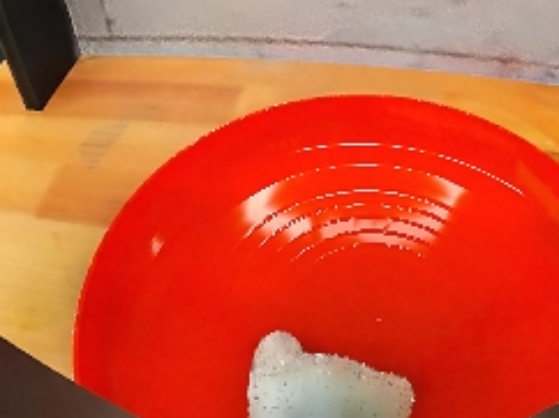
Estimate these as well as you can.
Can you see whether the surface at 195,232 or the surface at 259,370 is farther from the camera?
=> The surface at 195,232.
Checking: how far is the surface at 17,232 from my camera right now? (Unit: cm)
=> 18.5cm.
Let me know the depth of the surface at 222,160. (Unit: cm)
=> 18.7cm.
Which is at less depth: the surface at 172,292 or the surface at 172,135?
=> The surface at 172,292.
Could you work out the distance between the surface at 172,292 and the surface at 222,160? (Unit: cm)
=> 5.5cm.
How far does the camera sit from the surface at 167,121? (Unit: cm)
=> 22.0cm.
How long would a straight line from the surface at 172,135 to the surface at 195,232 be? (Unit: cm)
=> 5.8cm.
